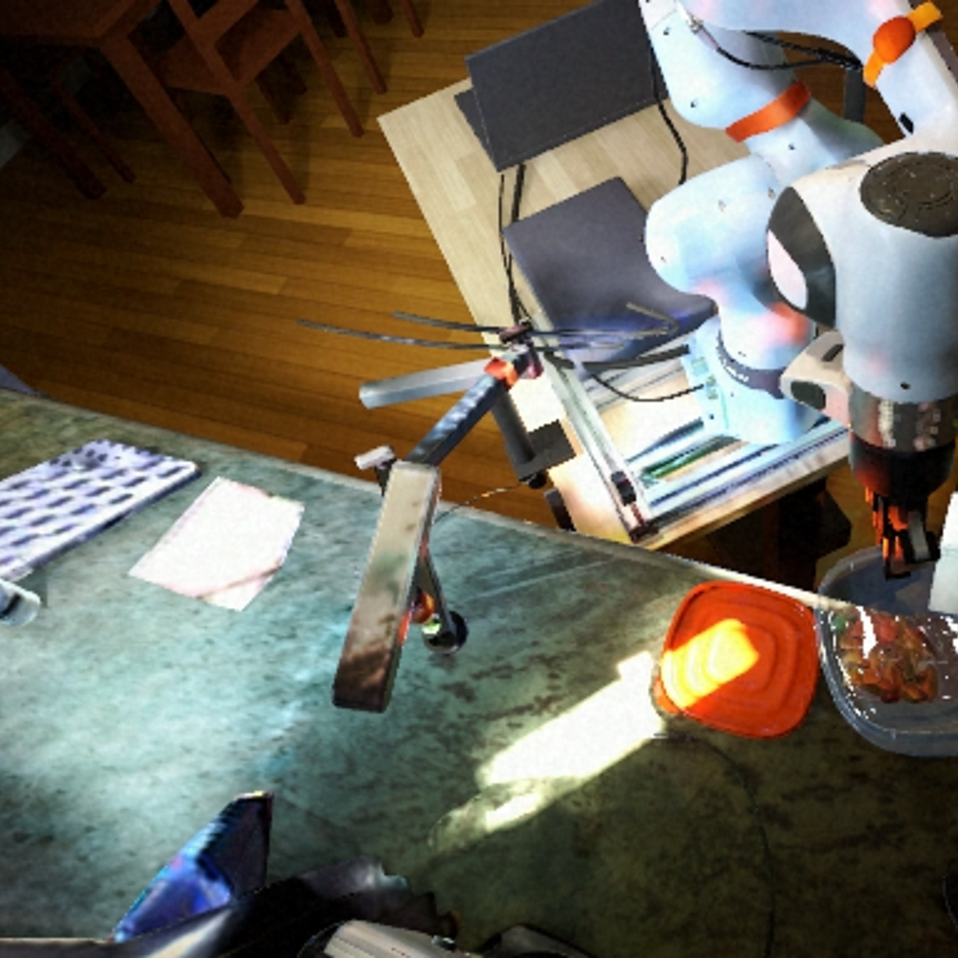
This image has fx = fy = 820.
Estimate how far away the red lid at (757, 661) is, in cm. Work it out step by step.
Physical size ≈ 15.9 cm
Endpoints: (666, 639), (818, 677)
Apparent size = √((818 − 666)² + (677 − 639)²) = 157 px
Distance from the camera = focal length × physical size ÷ apparent size = 820 × 15.9 ÷ 157 = 83.0 cm
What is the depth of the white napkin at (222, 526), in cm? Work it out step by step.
Physical size ≈ 16.5 cm
Endpoints: (195, 598), (238, 484)
Apparent size = √((238 − 195)² + (598 − 484)²) = 122 px
Distance from the camera = focal length × physical size ÷ apparent size = 820 × 16.5 ÷ 122 = 110.9 cm
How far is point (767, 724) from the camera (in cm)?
81.8
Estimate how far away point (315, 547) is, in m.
1.033
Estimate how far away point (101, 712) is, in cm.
96.8
